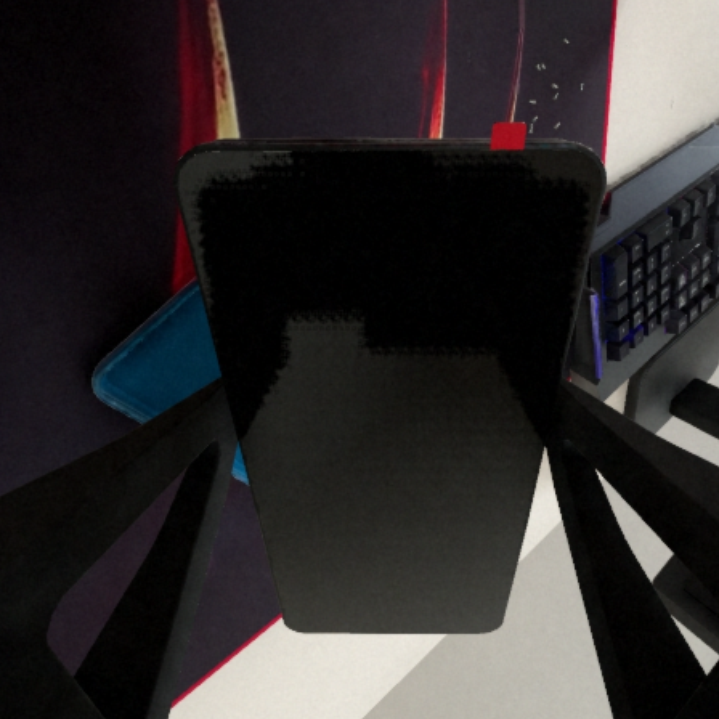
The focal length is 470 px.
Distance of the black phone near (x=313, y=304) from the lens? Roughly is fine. 9cm
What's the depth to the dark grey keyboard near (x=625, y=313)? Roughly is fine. 33cm
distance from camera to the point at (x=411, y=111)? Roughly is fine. 20cm
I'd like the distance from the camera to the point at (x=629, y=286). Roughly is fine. 33cm
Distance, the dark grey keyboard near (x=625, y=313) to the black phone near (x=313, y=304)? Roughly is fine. 32cm
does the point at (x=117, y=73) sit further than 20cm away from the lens no
